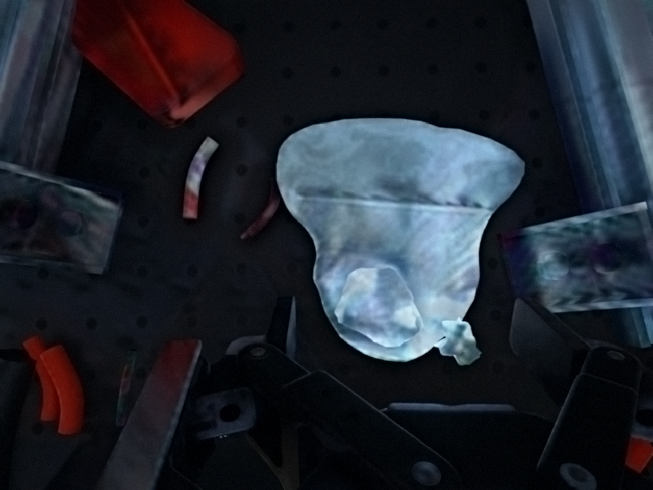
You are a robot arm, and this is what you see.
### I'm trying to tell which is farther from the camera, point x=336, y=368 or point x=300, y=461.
point x=336, y=368

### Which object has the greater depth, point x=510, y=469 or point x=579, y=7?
point x=579, y=7

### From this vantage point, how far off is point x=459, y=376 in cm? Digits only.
19

